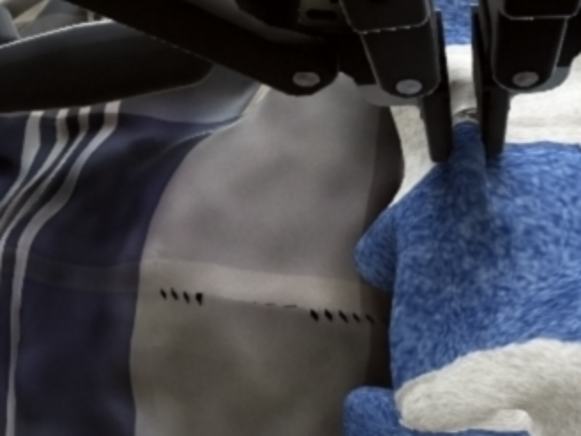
**Question:** Between the spot at pixel (189,110) and the spot at pixel (513,67), what's closest to the camera?
**Answer:** spot at pixel (513,67)

**Question:** How far is the spot at pixel (463,232) from where the picture was taken (mm)? Digits only.
**Answer:** 124

**Question:** Can you see whether the spot at pixel (159,359) or the spot at pixel (454,113) is farther from the camera?
**Answer:** spot at pixel (159,359)

**Question:** Quick one: depth of the spot at pixel (159,320) (mm)? Digits only.
**Answer:** 160

**Question:** Is the spot at pixel (55,163) at less than 360 millimetres from the camera?
**Answer:** Yes.

**Question:** Could you tell me how far apart the spot at pixel (189,110) and the spot at pixel (159,359) really are (mm)? Digits only.
**Answer:** 101

**Question:** In three-dimensional space, how far apart are the spot at pixel (513,67) and the spot at pixel (463,232) (mm)? Digits only.
**Answer:** 48

